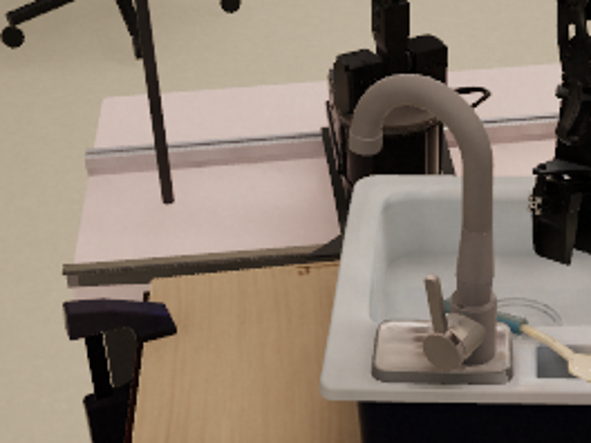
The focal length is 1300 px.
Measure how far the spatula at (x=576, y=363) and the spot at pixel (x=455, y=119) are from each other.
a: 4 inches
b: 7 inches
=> b
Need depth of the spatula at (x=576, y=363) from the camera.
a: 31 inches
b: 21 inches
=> a
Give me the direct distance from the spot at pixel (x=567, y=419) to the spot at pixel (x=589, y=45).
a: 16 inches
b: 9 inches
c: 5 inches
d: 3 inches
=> b
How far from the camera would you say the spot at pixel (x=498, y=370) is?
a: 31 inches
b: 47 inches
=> a
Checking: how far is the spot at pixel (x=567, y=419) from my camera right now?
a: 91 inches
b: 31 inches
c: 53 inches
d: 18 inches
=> b
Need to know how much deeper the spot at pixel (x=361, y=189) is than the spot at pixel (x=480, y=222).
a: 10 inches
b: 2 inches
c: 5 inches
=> a
